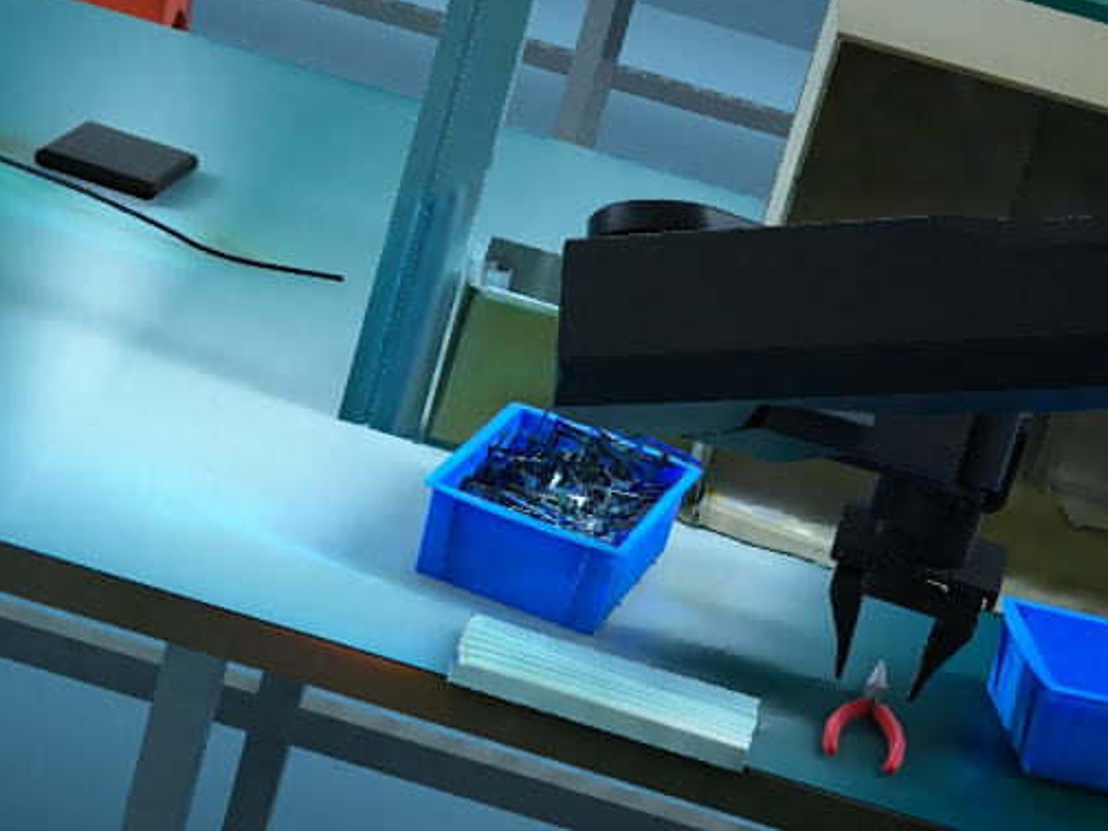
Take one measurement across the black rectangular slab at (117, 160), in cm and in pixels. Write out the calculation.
True size ~ 10.4 cm
Opposite edges: (55, 140), (178, 180)
Apparent size = sqrt((178 - 55)**2 + (180 - 140)**2) = 129 px
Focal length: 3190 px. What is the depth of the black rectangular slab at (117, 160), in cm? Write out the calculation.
Distance from the camera = focal length * true size / apparent size = 3190 * 10.4 / 129 = 257.2 cm
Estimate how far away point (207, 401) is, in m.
2.165
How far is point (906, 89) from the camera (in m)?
2.323
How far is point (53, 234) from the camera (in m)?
2.411
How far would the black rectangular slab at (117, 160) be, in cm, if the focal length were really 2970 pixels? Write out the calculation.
Distance from the camera = focal length * true size / apparent size = 2970 * 10.4 / 129 = 239.4 cm
